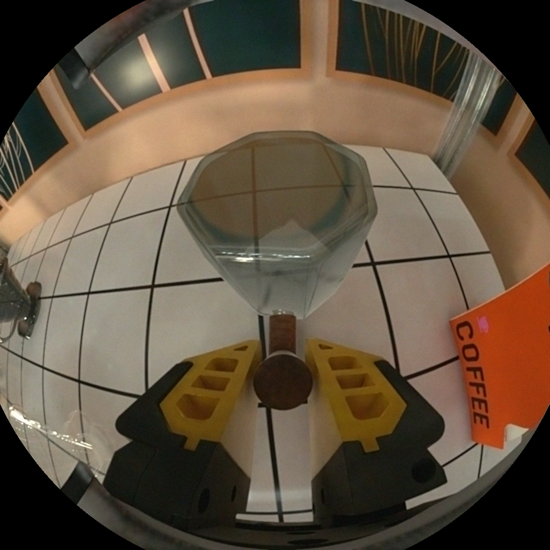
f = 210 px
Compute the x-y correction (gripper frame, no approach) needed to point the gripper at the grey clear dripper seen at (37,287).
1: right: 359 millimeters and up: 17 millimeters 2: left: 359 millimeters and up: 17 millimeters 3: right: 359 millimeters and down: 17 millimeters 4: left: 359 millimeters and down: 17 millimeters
4
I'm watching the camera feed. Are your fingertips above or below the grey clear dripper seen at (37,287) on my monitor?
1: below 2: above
1
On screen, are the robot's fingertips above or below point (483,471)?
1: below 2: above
2
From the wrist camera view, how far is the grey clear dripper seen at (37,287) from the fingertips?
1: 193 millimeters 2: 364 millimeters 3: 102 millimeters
2
